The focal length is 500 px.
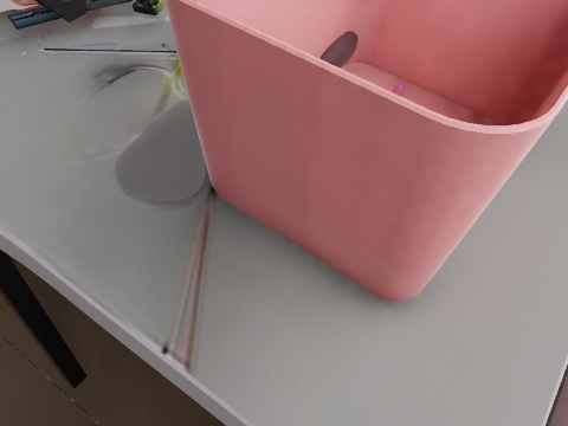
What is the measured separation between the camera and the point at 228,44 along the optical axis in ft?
0.536

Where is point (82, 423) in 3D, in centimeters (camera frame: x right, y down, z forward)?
(-35.9, 37.4, 89.4)

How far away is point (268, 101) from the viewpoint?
0.561 ft

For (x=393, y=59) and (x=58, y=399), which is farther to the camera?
(x=58, y=399)

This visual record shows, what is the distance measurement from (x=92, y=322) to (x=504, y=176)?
3.300 ft

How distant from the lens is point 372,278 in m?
0.210

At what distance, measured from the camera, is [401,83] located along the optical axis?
30.9 cm

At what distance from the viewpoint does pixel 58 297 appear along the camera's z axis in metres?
1.050

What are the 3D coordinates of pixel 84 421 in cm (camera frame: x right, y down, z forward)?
(-35.5, 37.2, 89.5)

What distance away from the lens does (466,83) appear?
0.293 m

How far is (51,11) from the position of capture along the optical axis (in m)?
0.318

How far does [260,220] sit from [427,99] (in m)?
0.141

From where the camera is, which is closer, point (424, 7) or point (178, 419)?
point (424, 7)

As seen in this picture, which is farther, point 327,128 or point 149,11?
point 149,11

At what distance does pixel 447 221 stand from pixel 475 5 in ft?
0.530

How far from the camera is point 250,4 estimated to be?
226mm

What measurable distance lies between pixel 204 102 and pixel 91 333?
0.923 meters

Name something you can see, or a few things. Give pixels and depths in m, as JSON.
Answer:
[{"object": "dark blue craft knife", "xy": [40, 18], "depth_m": 0.315}]
